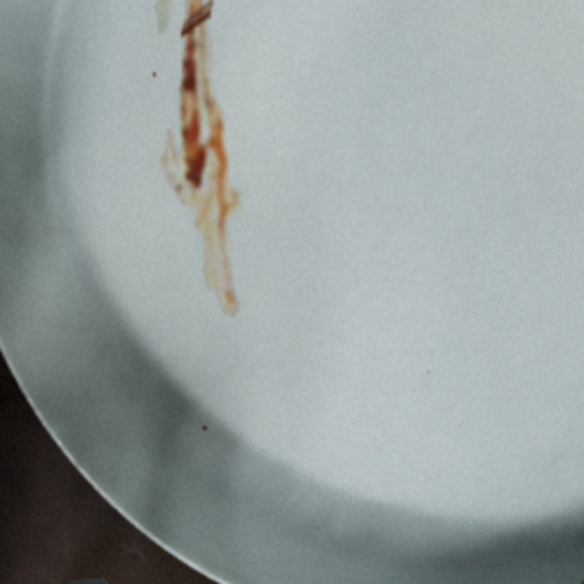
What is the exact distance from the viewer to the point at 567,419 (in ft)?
0.562

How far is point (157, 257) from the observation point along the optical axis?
0.206 metres

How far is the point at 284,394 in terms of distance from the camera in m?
0.196

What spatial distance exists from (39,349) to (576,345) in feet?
0.364

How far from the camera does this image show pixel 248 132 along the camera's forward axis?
0.637 feet

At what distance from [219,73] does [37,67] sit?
0.139 ft

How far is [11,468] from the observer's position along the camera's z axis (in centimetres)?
23.4

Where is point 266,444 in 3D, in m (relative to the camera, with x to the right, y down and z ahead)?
(-0.005, 0.032, 0.199)

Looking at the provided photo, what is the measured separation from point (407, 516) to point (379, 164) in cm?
7.0

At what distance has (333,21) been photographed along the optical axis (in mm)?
184

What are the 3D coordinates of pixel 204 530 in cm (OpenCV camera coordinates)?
(-1.7, 4.8, 19.2)

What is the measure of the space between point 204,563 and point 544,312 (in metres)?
0.082

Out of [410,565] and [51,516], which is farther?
[51,516]

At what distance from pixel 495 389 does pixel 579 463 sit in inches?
0.82

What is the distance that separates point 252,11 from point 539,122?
6.3 centimetres

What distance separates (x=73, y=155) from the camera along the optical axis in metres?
0.213

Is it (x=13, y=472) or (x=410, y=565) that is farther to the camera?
(x=13, y=472)

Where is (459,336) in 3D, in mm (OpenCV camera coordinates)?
(32, 9, 179)

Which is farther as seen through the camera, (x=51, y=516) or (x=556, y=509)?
(x=51, y=516)

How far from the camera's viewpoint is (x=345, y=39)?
18.3 centimetres

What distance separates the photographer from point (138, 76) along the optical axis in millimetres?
204
